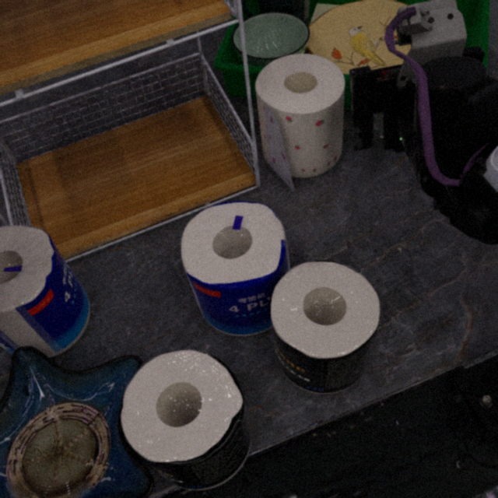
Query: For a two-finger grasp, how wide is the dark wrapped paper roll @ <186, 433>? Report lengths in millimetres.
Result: 135 mm.
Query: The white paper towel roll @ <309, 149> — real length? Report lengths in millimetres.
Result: 155 mm.
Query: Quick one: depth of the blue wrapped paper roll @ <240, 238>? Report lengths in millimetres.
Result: 554 mm.
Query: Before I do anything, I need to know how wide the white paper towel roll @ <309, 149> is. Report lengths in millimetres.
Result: 104 mm.
